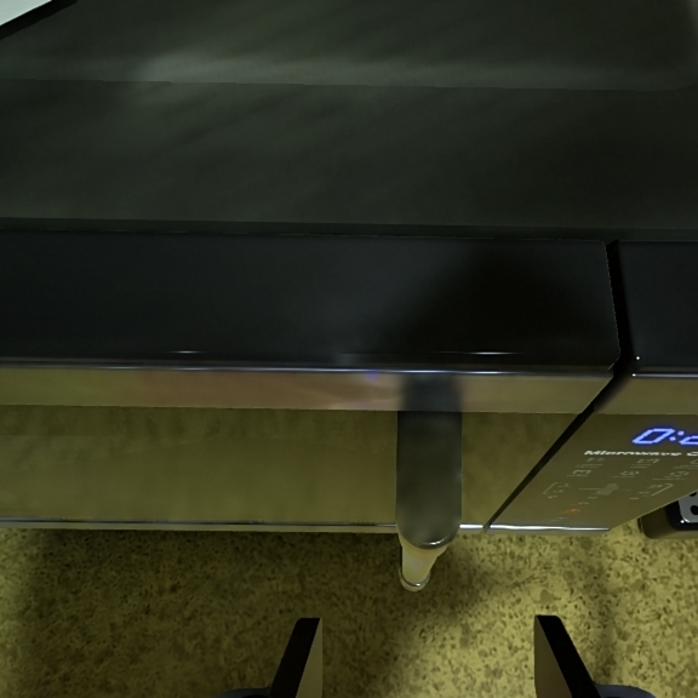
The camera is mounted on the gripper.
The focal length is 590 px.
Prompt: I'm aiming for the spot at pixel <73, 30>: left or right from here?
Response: left

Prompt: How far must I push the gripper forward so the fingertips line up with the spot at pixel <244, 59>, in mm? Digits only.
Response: 8

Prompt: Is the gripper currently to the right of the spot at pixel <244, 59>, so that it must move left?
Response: yes

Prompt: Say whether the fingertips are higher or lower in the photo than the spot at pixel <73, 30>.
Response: lower

